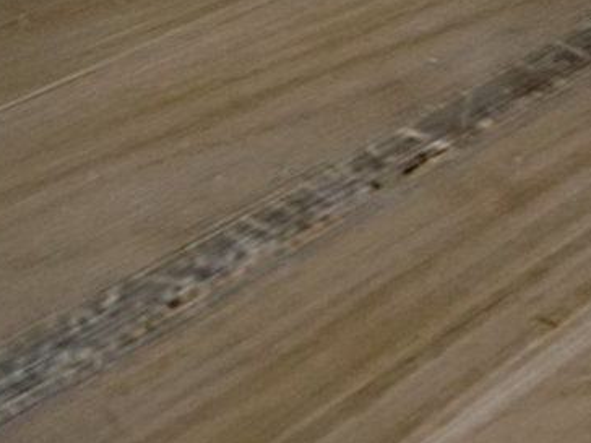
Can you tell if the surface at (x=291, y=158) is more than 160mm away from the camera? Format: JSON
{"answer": true}
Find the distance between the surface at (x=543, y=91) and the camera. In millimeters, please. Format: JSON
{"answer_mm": 367}
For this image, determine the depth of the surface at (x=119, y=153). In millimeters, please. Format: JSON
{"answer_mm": 352}
